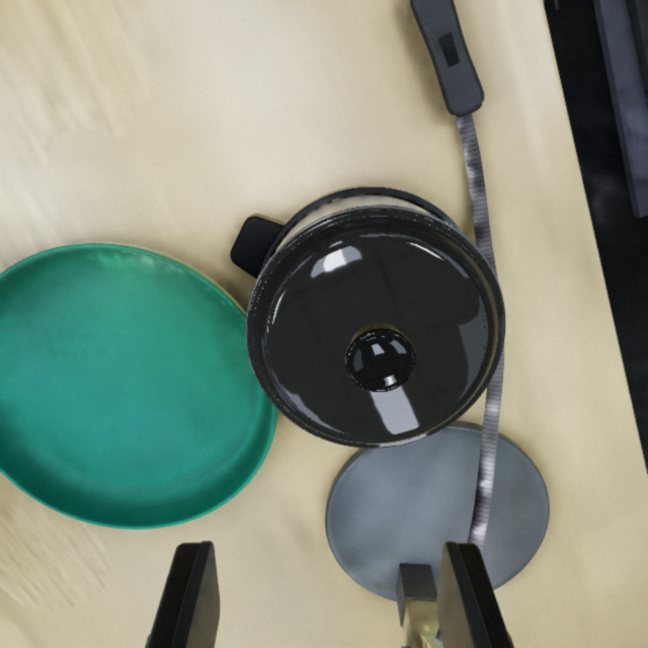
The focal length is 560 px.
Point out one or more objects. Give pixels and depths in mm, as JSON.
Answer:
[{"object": "black lamp cord switch", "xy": [450, 84], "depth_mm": 268}]

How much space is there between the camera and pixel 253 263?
0.995 ft

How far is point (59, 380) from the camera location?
0.34 m

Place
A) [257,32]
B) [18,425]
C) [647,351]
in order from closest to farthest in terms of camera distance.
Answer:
[257,32], [18,425], [647,351]

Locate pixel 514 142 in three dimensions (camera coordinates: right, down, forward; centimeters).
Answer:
(10.0, -9.5, 29.4)

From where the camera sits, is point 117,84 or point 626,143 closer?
point 117,84

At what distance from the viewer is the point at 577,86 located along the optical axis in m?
1.01

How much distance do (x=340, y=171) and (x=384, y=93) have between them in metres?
0.04

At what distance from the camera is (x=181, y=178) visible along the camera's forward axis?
30.1cm

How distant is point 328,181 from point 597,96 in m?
0.93

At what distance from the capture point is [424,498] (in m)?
0.36

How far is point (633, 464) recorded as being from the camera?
0.37 metres

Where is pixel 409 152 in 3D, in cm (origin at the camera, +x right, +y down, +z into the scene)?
(4.5, -9.0, 29.6)

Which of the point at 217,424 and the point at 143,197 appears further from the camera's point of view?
the point at 217,424

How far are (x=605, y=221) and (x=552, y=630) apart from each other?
34.92 inches

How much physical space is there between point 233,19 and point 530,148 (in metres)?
0.16

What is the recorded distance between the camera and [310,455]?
0.36 metres

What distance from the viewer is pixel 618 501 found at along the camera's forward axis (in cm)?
37.7
